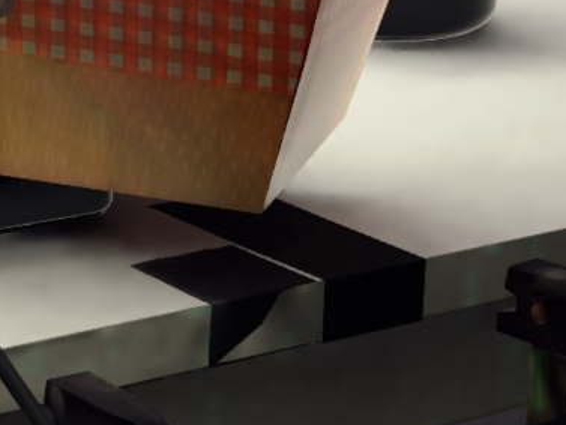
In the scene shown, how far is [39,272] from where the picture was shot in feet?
3.48

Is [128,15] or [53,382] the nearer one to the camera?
[53,382]

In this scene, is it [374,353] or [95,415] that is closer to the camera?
[95,415]

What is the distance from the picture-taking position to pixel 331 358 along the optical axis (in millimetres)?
1111

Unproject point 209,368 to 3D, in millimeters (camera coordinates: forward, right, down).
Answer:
(1074, -27, 57)

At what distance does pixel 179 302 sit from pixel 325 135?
5.21 inches

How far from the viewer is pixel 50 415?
1030mm

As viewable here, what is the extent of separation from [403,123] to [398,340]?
0.17 metres

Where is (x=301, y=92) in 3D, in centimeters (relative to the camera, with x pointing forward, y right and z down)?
(102.8, 0.6, -4.2)

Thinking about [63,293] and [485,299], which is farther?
[485,299]

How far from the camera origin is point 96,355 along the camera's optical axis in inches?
39.58

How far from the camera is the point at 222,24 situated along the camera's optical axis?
101.3 cm

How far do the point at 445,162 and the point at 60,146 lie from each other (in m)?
0.22

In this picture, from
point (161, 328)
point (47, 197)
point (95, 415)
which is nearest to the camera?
point (95, 415)

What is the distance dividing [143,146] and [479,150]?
237 millimetres

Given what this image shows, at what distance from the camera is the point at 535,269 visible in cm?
106.8

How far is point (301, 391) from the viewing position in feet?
3.63

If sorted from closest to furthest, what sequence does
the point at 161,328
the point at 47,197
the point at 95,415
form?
the point at 95,415 < the point at 161,328 < the point at 47,197

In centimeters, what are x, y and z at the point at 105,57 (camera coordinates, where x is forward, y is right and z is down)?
(103.0, -6.2, -5.5)

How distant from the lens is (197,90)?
40.39 inches

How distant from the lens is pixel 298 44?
1.01 meters

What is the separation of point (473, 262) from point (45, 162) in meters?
0.17
